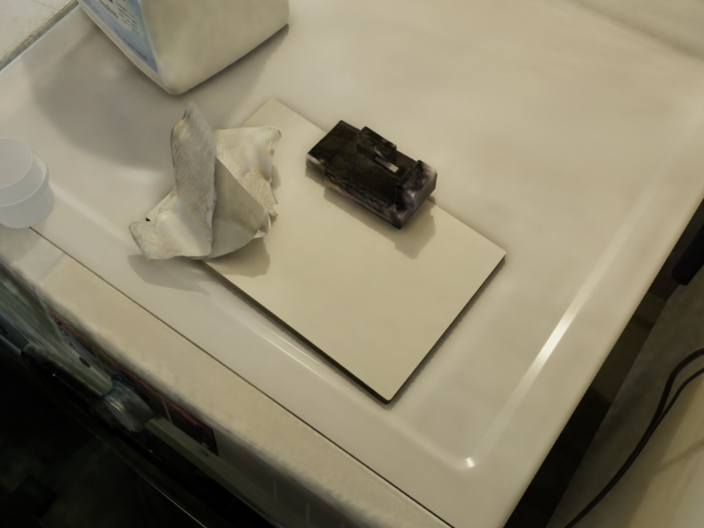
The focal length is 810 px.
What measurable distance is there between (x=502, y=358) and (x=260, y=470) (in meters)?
0.233

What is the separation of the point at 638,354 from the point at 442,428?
1.230 m

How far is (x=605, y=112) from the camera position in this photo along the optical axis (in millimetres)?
835

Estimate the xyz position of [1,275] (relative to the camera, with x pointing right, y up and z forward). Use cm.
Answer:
(-34.8, -1.1, 80.7)

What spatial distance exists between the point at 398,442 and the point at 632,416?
0.754m

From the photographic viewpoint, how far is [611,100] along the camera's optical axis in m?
0.842

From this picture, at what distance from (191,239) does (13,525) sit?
1.086 m

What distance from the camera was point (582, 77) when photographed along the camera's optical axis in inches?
33.75

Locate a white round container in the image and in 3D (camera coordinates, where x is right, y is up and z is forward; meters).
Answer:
(19, 188), at (-0.298, 0.068, 0.730)

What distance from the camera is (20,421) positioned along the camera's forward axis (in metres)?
1.736

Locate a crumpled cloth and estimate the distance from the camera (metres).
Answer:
[209,194], 0.698 metres

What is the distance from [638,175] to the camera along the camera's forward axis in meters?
0.797

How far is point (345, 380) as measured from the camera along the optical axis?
703mm

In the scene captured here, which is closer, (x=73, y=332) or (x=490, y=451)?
(x=490, y=451)

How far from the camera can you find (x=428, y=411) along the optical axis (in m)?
0.689

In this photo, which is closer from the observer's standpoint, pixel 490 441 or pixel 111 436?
pixel 490 441

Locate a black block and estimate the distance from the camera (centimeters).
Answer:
(398, 196), 73.7 centimeters

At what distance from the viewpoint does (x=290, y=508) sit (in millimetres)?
746

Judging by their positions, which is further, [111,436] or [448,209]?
[111,436]

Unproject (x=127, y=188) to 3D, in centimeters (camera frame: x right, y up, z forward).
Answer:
(-22.1, 7.4, 80.1)
